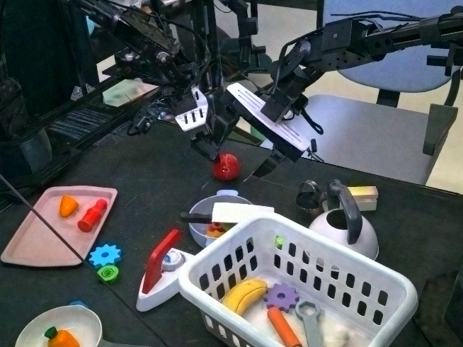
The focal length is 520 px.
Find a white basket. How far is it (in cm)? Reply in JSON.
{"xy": [341, 326], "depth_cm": 74.8}
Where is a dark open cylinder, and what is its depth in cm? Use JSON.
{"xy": [311, 196], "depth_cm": 97.2}
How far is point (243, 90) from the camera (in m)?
0.799
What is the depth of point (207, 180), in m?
1.070
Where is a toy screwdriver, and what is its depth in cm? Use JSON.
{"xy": [277, 319], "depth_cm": 73.7}
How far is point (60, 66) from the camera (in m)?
1.348
